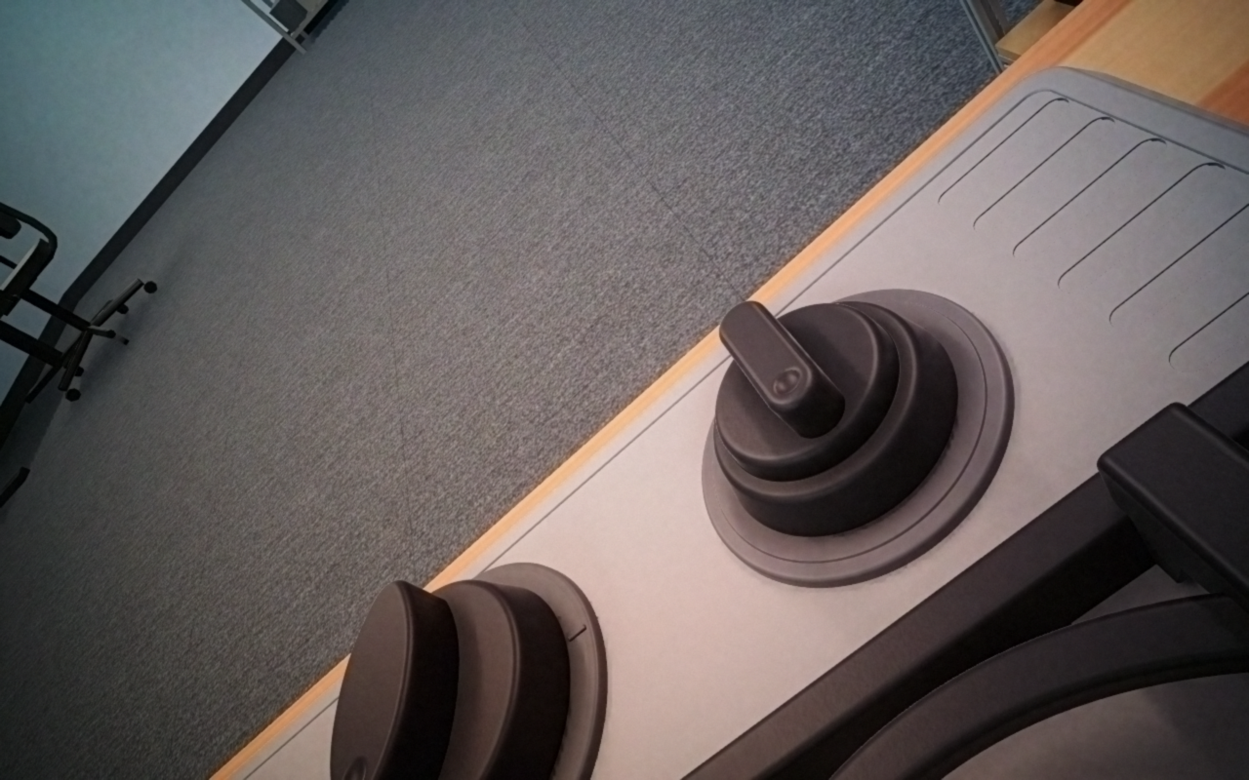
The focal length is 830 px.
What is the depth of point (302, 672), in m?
1.24
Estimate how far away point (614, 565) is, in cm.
13.9
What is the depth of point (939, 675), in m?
0.09
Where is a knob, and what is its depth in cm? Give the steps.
Location: (798, 450)
Edge pixels: (714, 418), (955, 420)
Span in pixels = √((955 - 714)² + (420 - 418)²) = 241 px
Actual span ≈ 3.2 cm
Depth = focal length · actual span / span in pixels = 830 · 3.2 / 241 = 11.0 cm
